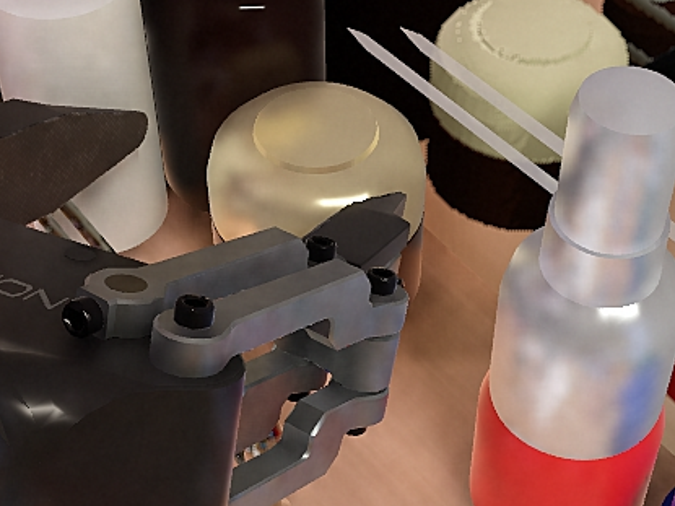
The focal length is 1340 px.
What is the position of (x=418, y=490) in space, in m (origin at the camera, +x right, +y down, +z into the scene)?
(0.018, 0.052, 0.290)

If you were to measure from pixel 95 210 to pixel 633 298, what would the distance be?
0.147 metres

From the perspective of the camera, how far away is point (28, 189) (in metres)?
0.265

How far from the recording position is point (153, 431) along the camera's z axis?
173 millimetres

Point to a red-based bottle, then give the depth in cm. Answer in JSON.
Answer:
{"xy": [600, 443], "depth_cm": 24.7}

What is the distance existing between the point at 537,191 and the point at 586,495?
7.3cm

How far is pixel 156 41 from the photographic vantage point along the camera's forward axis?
31.6 centimetres

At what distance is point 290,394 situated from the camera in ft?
0.737

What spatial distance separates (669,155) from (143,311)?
8.6 cm

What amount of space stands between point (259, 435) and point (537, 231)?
6.6 cm

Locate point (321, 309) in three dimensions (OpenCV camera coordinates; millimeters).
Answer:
(-2, 8, 196)

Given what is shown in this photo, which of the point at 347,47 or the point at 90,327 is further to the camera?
the point at 347,47

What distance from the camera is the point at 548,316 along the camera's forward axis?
232 millimetres

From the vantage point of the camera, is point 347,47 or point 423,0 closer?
point 423,0

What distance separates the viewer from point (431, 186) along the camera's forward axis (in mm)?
335

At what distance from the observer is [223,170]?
0.297 meters

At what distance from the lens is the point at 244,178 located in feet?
0.961
